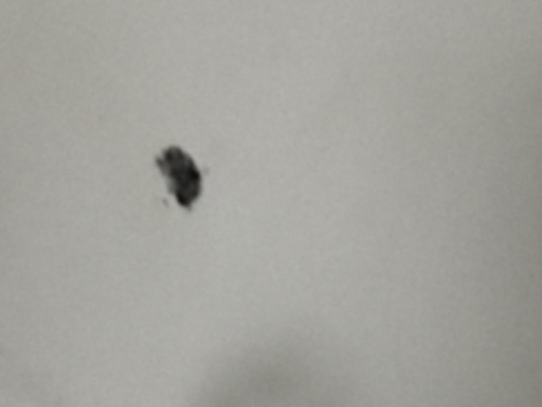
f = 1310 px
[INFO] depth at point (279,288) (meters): 0.237
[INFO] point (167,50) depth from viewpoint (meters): 0.240
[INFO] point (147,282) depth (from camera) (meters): 0.235
